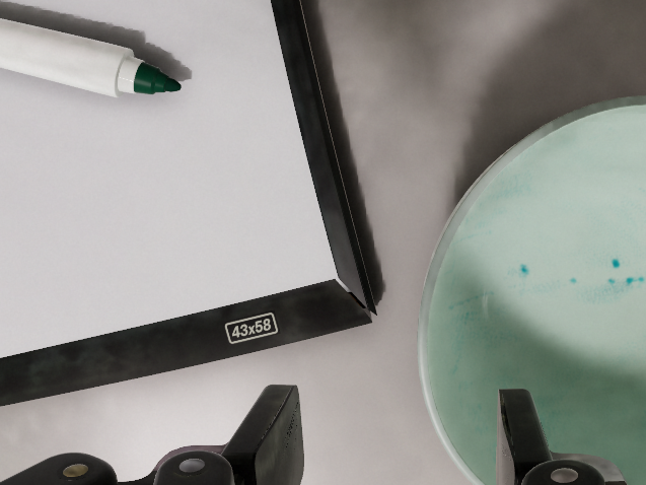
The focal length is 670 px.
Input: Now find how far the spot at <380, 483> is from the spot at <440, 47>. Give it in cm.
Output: roughly 18.7 centimetres
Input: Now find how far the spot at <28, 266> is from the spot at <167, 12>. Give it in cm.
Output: roughly 11.4 centimetres
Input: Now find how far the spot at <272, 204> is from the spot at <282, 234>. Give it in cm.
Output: roughly 1.2 centimetres
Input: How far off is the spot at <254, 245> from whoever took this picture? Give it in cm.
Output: roughly 25.5 centimetres
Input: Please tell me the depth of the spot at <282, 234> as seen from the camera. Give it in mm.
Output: roughly 254 millimetres
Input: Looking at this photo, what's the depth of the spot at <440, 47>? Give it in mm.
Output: roughly 256 millimetres
